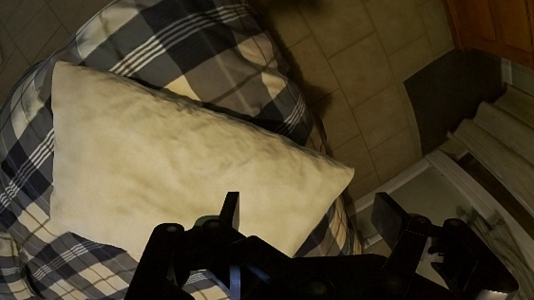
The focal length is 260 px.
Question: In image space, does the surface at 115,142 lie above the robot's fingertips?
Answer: yes

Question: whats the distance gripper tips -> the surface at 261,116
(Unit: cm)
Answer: 41.8

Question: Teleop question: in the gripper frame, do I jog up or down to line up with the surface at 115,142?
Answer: down

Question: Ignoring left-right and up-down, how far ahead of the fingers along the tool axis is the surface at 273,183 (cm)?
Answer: 33.3

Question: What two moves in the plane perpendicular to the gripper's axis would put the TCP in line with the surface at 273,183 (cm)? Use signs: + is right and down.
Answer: [-0.7, 12.5]

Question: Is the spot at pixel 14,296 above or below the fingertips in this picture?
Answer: below

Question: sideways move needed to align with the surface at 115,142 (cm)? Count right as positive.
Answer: -31.1

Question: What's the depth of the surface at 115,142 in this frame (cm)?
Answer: 46.9

